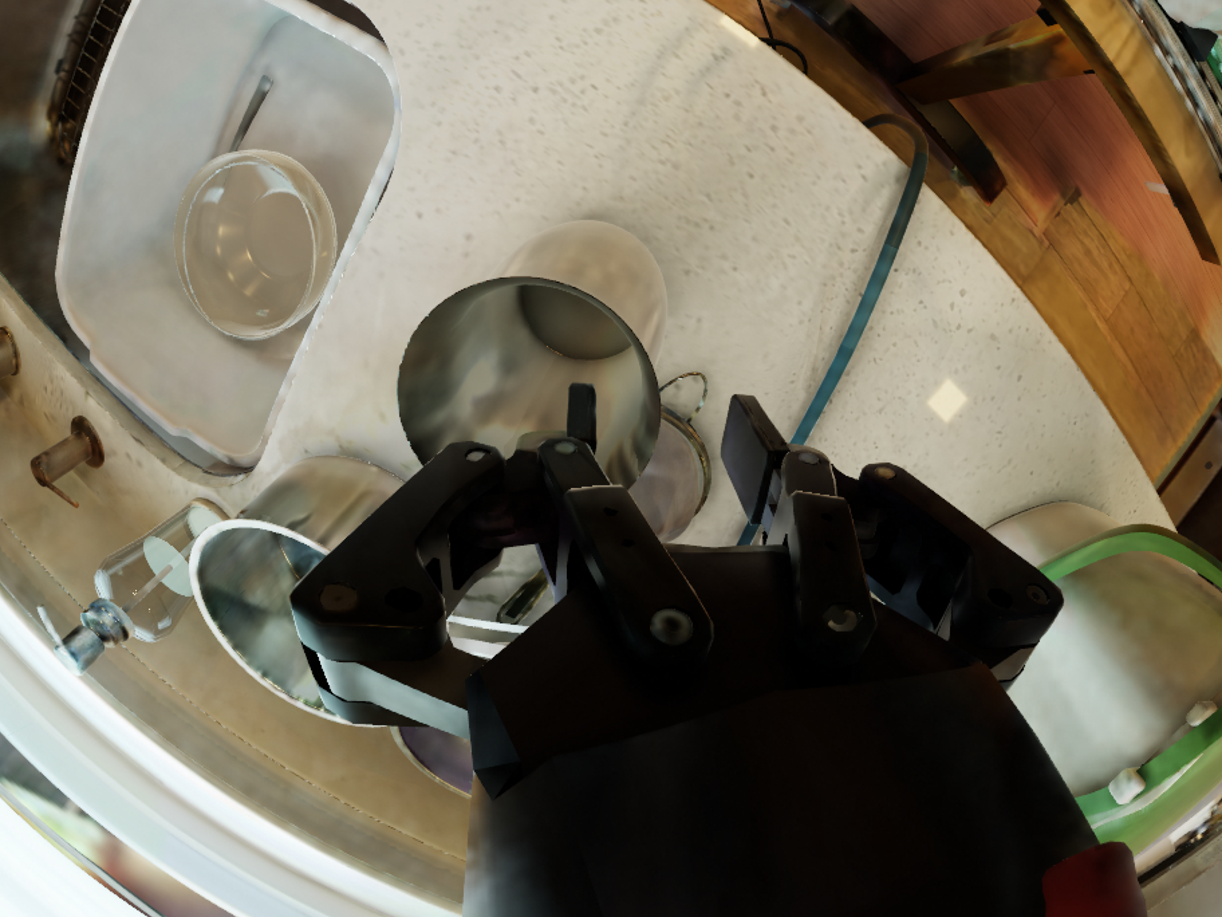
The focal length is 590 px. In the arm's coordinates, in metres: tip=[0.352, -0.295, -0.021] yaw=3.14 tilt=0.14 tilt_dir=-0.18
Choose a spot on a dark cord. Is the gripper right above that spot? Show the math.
Dark cord: pixel (836, 366)
Going straight down, the gripper lands at: (660, 346)
Error right in the image ≈ 0.098 m
Error up in the image ≈ -0.019 m
Image right, in the arm's axes = (cos(yaw), sin(yaw)) = (cos(3.14), sin(3.14)) = (-1.000, 0.002)
Image up, in the arm's axes = (-sin(yaw), cos(yaw)) = (-0.002, -1.000)
Move = error right · image right + error up · image up = 0.098 · (-1.000, 0.002) + (-0.019) · (-0.002, -1.000) = (-0.098, 0.019) m
New position = tip + move = (0.352, -0.295) + (-0.098, 0.019) = (0.254, -0.276) m
Distance to move = √((-0.098)² + 0.019²) = 0.100 m
Lined up (within 0.02 m)? 0.100 ≥ 0.02, so no
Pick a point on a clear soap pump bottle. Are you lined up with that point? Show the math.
Clear soap pump bottle: pixel (129, 595)
Going straight down, the gripper lands at: (660, 346)
Error right in the image ≈ -0.330 m
Error up in the image ≈ -0.200 m
Image right, in the arm's axes = (cos(yaw), sin(yaw)) = (cos(3.14), sin(3.14)) = (-1.000, 0.002)
Image up, in the arm's axes = (-sin(yaw), cos(yaw)) = (-0.002, -1.000)
Move = error right · image right + error up · image up = -0.330 · (-1.000, 0.002) + (-0.200) · (-0.002, -1.000) = (0.330, 0.199) m
New position = tip + move = (0.352, -0.295) + (0.330, 0.199) = (0.682, -0.096) m
Distance to move = √(0.330² + 0.199²) = 0.385 m
Lined up (within 0.02 m)? 0.385 ≥ 0.02, so no
